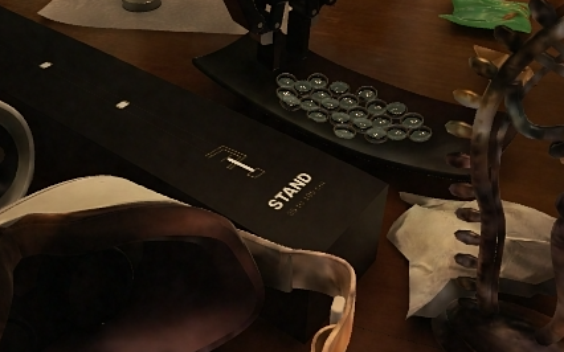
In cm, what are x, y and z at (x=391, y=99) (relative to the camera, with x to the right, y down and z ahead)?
(9.1, -6.4, 54.5)

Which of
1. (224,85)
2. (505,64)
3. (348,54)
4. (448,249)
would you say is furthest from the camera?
(348,54)

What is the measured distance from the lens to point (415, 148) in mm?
494

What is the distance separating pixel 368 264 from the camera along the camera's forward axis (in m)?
0.41

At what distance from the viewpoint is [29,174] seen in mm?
437

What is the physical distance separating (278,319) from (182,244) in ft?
0.25

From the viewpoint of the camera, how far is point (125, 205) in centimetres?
31.4

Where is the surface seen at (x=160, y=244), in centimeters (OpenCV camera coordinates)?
(-6.9, 3.9, 36.1)

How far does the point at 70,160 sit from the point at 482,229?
0.27m

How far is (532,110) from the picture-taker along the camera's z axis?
0.56 meters

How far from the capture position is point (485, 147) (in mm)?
302

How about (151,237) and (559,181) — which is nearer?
(151,237)

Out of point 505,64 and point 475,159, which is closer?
point 505,64

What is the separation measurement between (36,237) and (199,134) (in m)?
0.13

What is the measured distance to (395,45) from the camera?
650 mm

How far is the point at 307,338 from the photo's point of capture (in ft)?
1.21

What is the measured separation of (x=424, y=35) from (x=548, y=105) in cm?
15.4

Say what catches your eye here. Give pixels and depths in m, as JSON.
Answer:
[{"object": "openwork metal sculpture", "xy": [539, 350], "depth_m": 0.339}]
